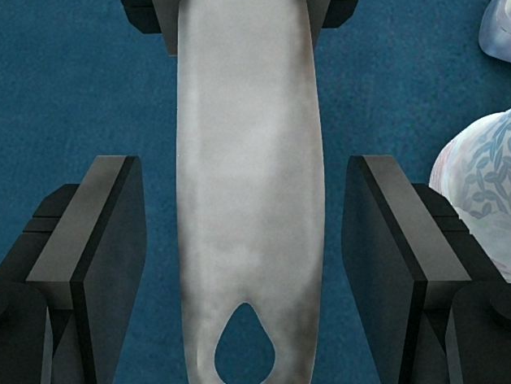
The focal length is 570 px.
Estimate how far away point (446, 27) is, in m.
0.291
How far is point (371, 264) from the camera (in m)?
0.084
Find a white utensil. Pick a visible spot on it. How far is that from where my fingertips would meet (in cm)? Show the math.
Where the fingertips would meet: at (244, 219), depth ≈ 9.8 cm
White utensil: at (231, 142), depth ≈ 8.7 cm
Forward = object depth - fingertip depth = 8.7 - 9.8 = -1.1 cm
Right of the fingertips ≈ -0.2 cm
Down from the fingertips ≈ -1.3 cm
Total distance = √(forward² + right² + down²) = √((-1.1)² + (-0.2)² + (-1.3)²) = 1.7 cm
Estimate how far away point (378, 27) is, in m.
0.291
